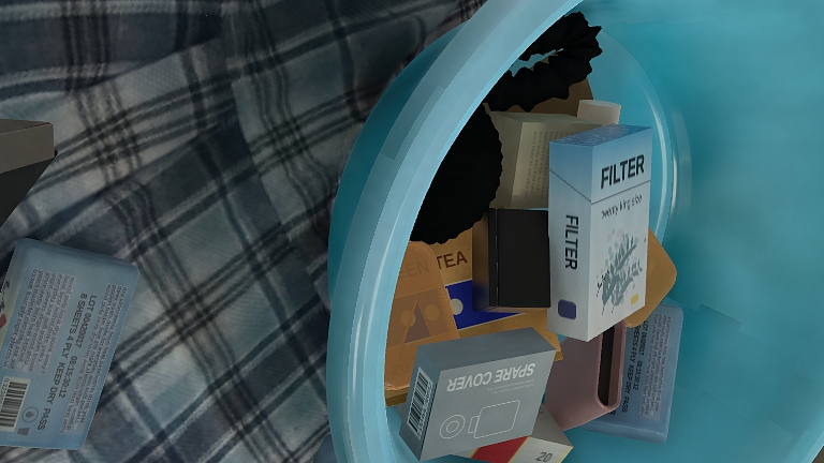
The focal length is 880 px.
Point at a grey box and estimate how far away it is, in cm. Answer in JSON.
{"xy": [498, 378], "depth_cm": 37.3}
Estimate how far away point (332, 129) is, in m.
0.403
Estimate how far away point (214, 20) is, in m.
0.353
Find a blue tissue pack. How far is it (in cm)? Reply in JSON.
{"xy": [69, 370], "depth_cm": 32.8}
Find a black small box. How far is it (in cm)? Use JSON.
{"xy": [526, 285], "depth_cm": 38.5}
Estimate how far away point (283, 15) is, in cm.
37.2
